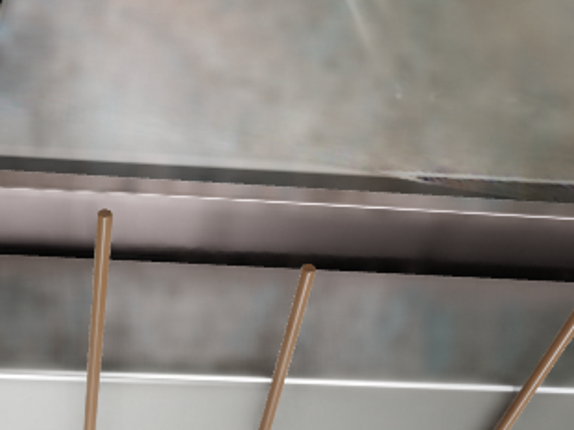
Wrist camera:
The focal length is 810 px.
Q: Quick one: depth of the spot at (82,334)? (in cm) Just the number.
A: 19.0
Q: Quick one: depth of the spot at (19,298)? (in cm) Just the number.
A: 19.5
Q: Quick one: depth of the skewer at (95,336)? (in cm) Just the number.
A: 17.1
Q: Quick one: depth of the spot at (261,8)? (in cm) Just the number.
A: 35.0
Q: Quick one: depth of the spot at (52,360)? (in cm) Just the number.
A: 18.3
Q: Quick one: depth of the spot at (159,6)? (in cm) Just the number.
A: 33.6
